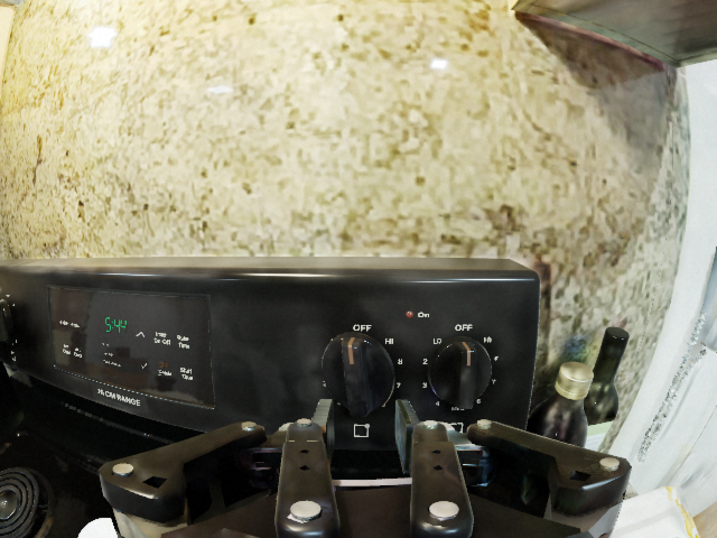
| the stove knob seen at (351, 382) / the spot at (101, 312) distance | 24.8 cm |
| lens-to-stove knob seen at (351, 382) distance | 19.7 cm |
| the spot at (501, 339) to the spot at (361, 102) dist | 22.7 cm |
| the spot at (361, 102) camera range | 26.2 cm |
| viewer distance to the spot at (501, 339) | 22.1 cm |
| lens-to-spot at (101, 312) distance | 24.3 cm |
